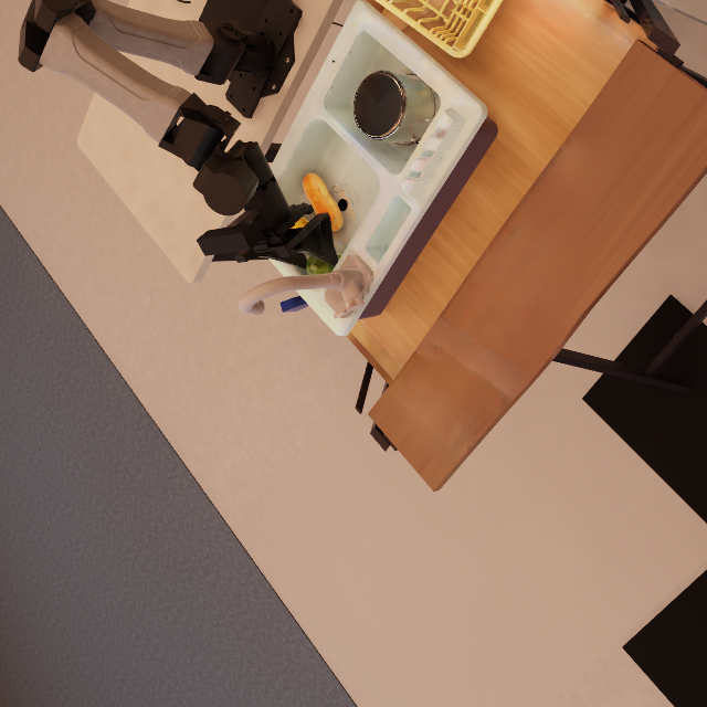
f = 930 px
(1) what's the real distance the yellow dish rack located at (487, 12) to pixel (542, 299)
Options: 0.68 metres | 0.37 metres | 0.20 metres
Solution: 0.37 metres
(2) Distance between pixel (114, 6) and pixel (25, 35) please
Options: 0.15 metres | 0.08 metres
Solution: 0.15 metres
(3) From the camera, how far is pixel (261, 204)?
Options: 4.59 metres | 2.37 metres | 1.23 metres | 8.87 metres
Solution: 1.23 metres
(4) What's the camera's distance to the yellow dish rack located at (487, 12)?
Options: 0.55 metres | 2.42 metres | 1.15 metres
Solution: 1.15 metres
(5) Which would the camera see as farther away: pixel (278, 652) or pixel (561, 346)?
Options: pixel (278, 652) | pixel (561, 346)
Solution: pixel (278, 652)
(6) Which one is closer up, pixel (114, 6) or pixel (542, 299)?
Options: pixel (542, 299) | pixel (114, 6)
Solution: pixel (542, 299)
